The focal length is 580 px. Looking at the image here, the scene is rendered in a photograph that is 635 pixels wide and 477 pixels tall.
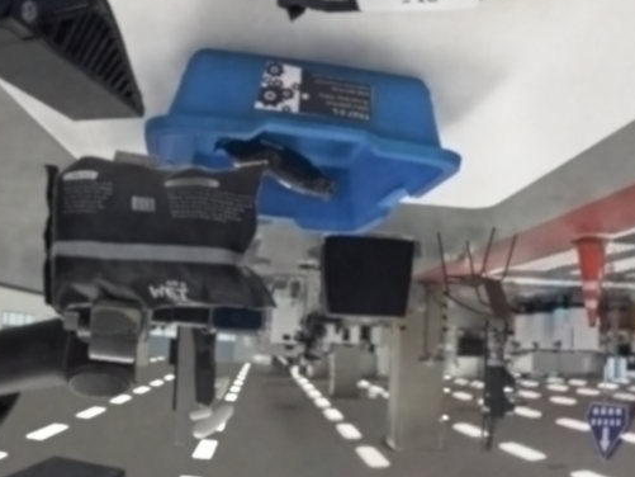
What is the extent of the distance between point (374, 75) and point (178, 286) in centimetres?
24.3

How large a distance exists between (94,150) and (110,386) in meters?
0.297

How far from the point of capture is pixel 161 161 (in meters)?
0.455

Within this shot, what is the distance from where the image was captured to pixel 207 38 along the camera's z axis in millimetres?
405

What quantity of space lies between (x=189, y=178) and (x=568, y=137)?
41.9 cm

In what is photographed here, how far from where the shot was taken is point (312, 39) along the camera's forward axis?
40.2 cm

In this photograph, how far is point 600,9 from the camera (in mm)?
321

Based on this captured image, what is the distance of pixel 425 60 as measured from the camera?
0.420 metres

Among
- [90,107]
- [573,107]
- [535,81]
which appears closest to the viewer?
[90,107]

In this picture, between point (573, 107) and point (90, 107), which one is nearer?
point (90, 107)

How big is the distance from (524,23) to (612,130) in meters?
0.226

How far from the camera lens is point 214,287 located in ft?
0.930

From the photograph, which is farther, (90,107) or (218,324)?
(218,324)

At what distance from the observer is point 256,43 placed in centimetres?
41.1

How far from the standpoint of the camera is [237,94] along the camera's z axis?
40.2cm

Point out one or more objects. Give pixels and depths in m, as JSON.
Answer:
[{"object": "black packet", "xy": [311, 175], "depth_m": 0.588}]

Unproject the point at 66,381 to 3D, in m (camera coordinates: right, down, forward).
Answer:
(-0.250, 0.141, 0.529)

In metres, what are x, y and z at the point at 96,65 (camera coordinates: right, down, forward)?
(-0.058, -0.045, 0.139)
